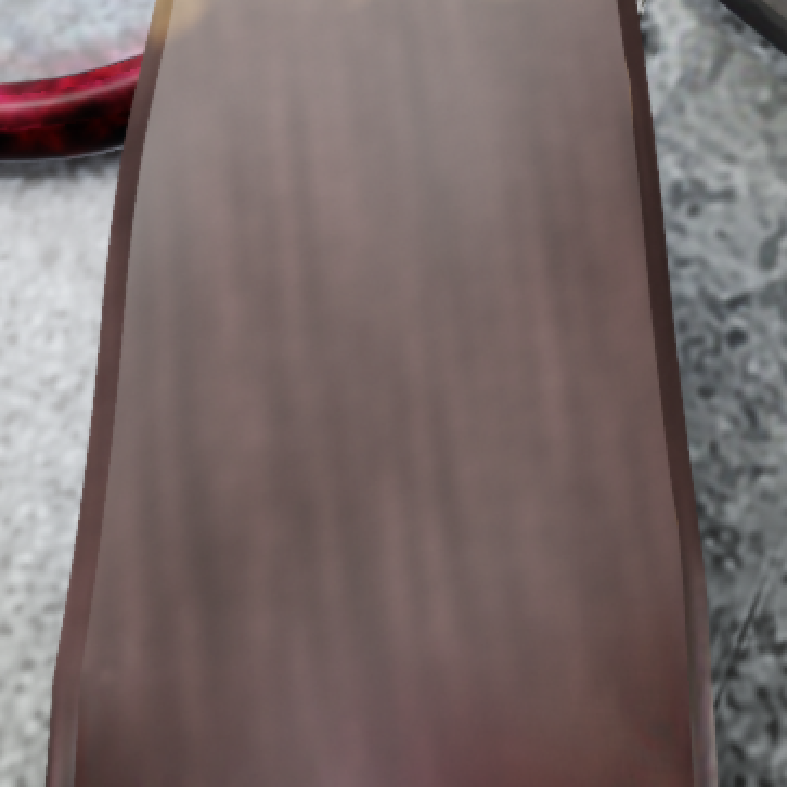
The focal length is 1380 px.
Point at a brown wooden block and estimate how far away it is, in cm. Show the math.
Location: (315, 354)
Endpoints: (98, 362), (678, 362)
Size in the image = 678 − 98 = 580 px
True size ≈ 6.3 cm
Distance = focal length × true size ÷ size in the image = 1380 × 6.3 ÷ 580 = 15.0 cm
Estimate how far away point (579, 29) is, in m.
0.16
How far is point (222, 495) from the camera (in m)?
0.14
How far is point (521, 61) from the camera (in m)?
0.16
